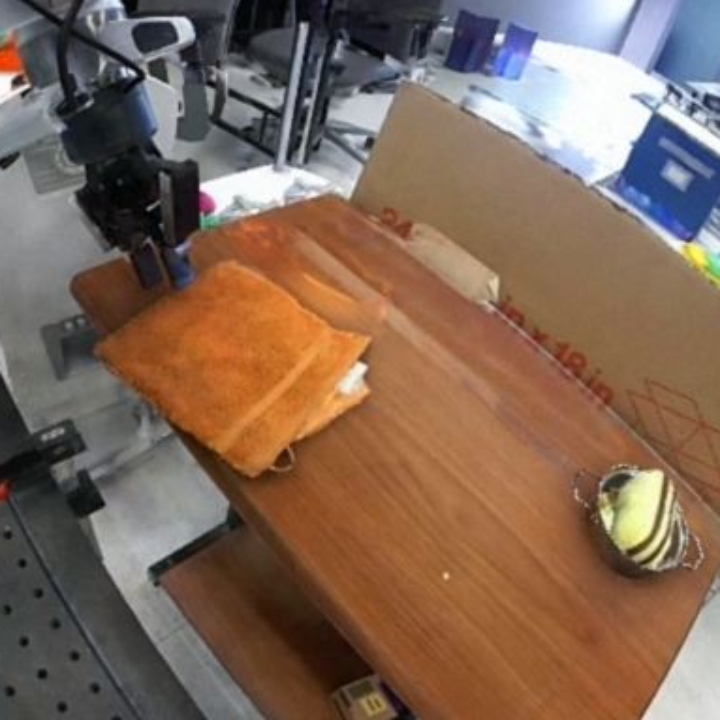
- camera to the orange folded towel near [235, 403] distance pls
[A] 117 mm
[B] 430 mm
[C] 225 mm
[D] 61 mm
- [B]
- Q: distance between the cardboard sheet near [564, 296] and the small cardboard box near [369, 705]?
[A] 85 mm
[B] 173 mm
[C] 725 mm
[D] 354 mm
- [C]
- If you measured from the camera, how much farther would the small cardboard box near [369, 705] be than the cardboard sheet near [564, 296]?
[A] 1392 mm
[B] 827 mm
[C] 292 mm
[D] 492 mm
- [C]
